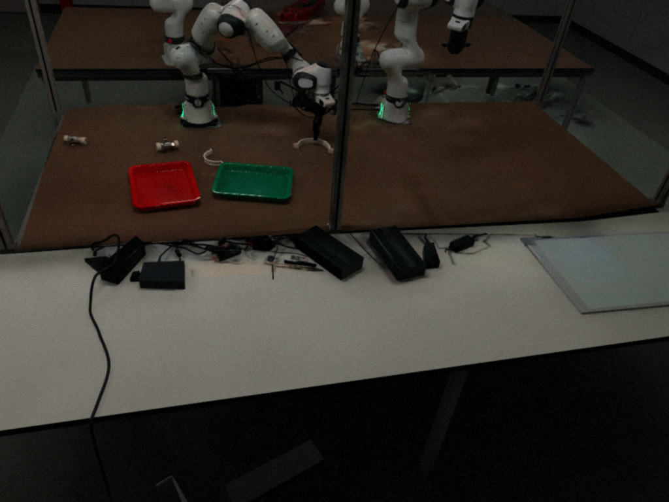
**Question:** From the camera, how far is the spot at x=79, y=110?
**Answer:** 284 centimetres.

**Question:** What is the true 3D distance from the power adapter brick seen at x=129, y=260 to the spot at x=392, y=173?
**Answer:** 128 centimetres.

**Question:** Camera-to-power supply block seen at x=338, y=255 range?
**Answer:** 200 centimetres.

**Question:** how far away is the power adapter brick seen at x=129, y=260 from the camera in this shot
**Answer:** 189 centimetres.

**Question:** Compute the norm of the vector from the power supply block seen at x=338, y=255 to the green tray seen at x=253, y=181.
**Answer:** 66 centimetres.

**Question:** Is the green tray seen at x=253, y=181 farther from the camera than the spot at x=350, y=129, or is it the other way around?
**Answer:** The spot at x=350, y=129.

